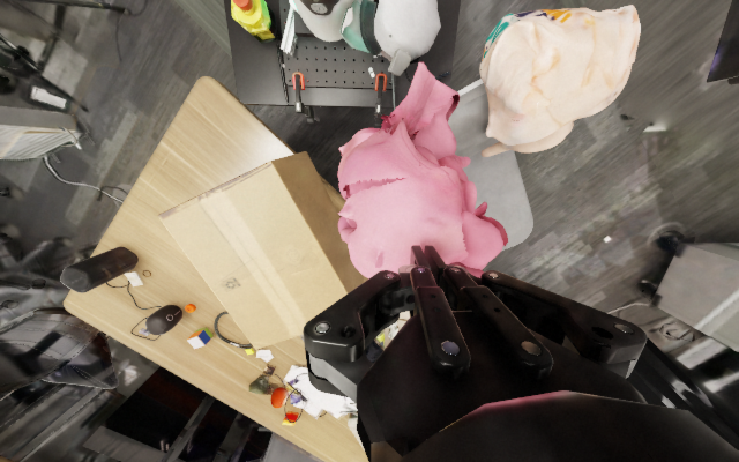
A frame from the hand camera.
Q: Depth of the red orange ball @ (281,400) from the viewer in inches? Roughly is fine.
A: 41
Q: What's the camera's distance to the peach cloth @ (547,77) in inches? Roughly is fine.
A: 13
Q: Estimate the real-world distance between the pink shirt @ (389,178) and pixel (372,162). (Unit: inches) Roughly is fine.
A: 1
